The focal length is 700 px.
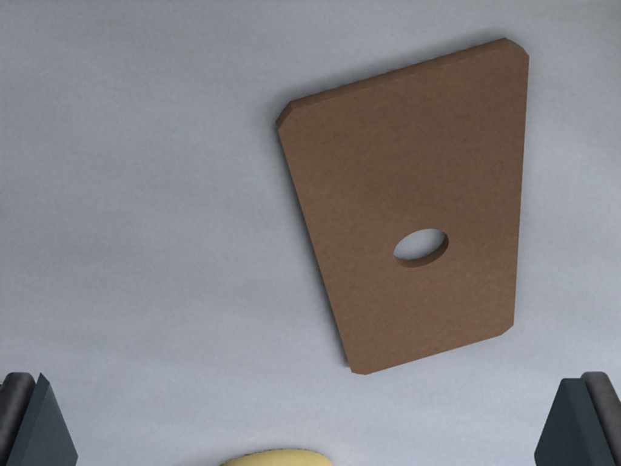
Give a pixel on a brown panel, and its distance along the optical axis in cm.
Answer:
(427, 132), 26.1 cm

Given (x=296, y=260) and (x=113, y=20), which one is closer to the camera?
(x=113, y=20)

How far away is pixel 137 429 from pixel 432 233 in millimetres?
201

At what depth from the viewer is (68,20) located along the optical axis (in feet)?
0.674

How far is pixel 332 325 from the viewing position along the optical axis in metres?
0.353

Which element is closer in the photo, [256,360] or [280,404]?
[256,360]

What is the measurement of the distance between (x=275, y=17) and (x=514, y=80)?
0.091m

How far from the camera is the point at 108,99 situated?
0.748ft

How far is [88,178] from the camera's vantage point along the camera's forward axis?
250mm

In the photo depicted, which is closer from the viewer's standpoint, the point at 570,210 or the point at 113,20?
the point at 113,20

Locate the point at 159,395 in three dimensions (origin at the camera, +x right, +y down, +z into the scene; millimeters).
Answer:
(-79, 86, 367)

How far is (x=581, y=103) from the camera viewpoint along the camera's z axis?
0.903 ft

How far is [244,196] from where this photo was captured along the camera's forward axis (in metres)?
0.274

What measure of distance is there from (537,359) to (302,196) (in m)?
0.231

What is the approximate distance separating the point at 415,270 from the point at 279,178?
90 millimetres

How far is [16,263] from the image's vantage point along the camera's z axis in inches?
10.77

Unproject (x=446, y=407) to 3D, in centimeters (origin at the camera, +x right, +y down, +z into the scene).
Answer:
(8.8, 11.3, 45.1)

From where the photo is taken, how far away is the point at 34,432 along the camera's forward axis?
0.100 metres
